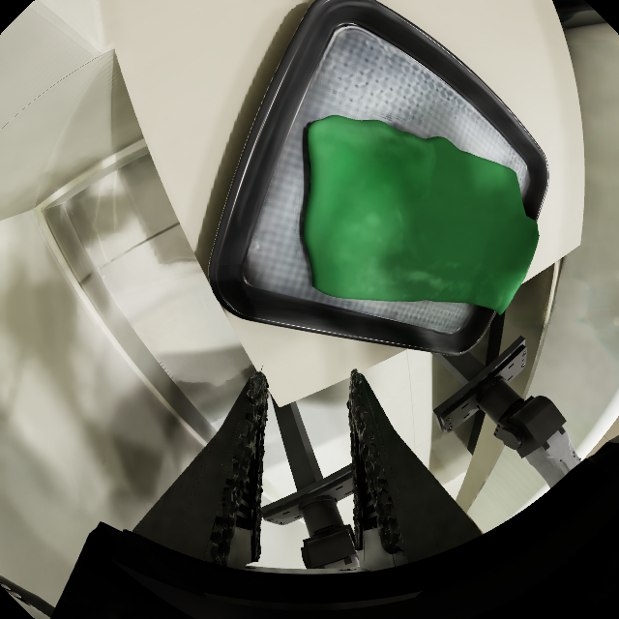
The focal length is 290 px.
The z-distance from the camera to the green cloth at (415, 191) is 165 mm.
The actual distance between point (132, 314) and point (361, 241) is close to 547 mm.
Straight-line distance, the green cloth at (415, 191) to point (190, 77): 153 mm.
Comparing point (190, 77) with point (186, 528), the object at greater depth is point (190, 77).
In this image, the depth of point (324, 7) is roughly 91 mm.
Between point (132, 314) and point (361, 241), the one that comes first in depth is point (361, 241).
